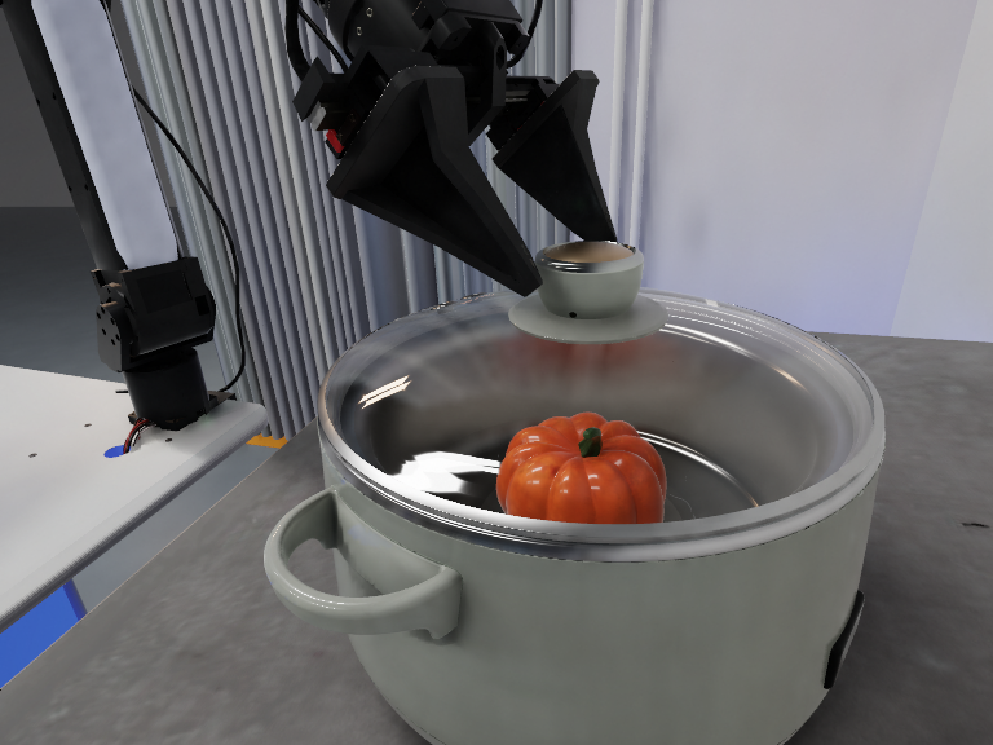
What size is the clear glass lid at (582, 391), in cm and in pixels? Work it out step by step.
Real size ~ 22.2 cm
Edges: (319, 391), (876, 391)
Size in the image = 876 - 319 = 557 px
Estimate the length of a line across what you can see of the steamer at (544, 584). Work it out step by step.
Real size ~ 19.8 cm
Edges: (269, 578), (863, 593)
Size in the image = sqrt((863 - 269)**2 + (593 - 578)**2) = 594 px
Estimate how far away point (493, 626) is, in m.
0.174
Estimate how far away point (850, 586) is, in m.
0.199
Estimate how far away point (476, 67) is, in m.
0.229
